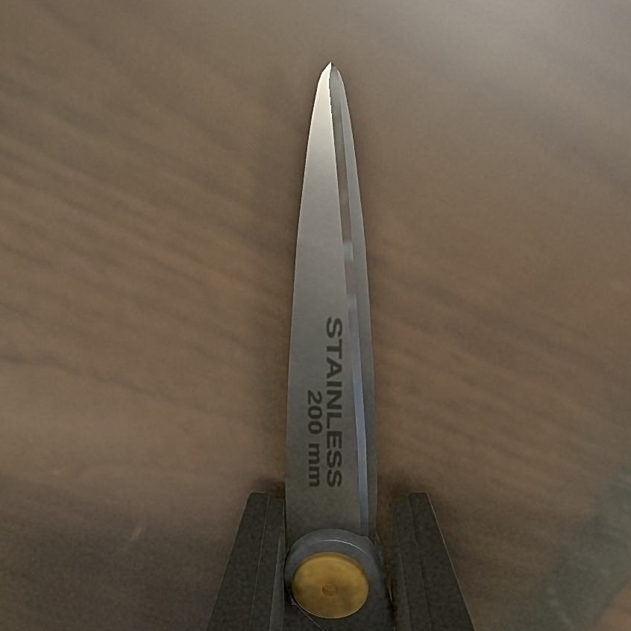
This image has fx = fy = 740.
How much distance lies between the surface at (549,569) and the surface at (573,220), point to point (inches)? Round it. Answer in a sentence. The straight-line distance between the surface at (549,569) and the surface at (573,220) is 3 in.
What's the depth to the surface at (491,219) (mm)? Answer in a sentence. Looking through the camera, the surface at (491,219) is about 144 mm away.
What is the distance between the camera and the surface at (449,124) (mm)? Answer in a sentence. The depth of the surface at (449,124) is 139 mm.
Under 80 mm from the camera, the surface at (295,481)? nope
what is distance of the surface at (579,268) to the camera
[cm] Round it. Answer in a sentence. The estimated depth of the surface at (579,268) from the camera is 15 cm.
